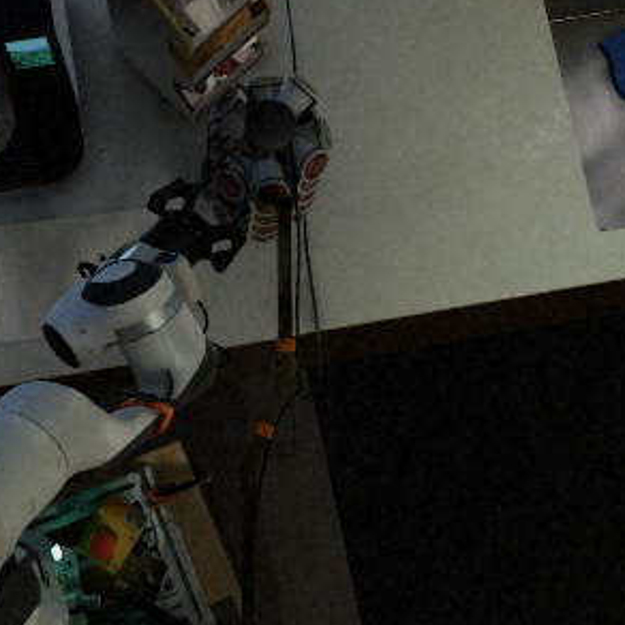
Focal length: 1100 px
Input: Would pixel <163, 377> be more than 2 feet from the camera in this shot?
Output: yes
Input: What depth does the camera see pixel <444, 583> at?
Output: 8.3 feet
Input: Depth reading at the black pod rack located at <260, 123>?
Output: 4.6 feet
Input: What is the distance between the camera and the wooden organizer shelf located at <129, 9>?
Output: 5.0 feet
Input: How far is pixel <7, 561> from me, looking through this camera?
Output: 3.4 feet
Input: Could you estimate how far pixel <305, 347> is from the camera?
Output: 6.8 feet
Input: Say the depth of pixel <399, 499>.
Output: 8.3 feet
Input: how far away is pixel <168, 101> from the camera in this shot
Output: 5.7 feet
